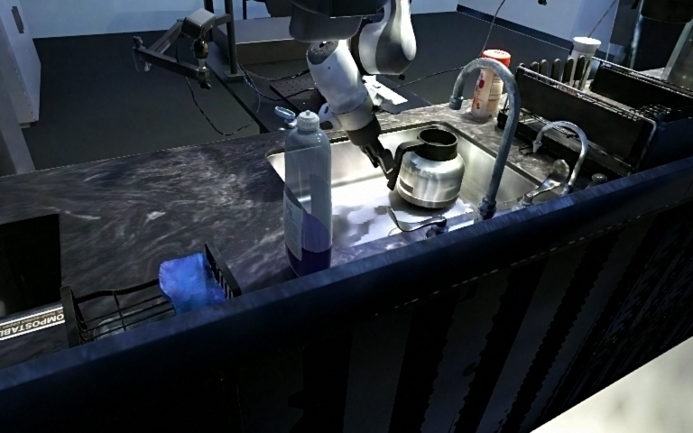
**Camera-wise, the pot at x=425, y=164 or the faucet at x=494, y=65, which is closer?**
faucet

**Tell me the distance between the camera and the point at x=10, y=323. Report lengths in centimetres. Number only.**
61.2

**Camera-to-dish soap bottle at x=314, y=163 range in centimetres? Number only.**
58.6

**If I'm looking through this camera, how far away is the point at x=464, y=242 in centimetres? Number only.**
66.8

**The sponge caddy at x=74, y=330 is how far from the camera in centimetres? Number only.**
50.0

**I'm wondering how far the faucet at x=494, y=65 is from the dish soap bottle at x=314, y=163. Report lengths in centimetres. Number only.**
33.7

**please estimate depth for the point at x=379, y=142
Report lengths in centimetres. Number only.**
98.6

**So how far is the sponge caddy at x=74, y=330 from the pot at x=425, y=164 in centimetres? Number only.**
81.6

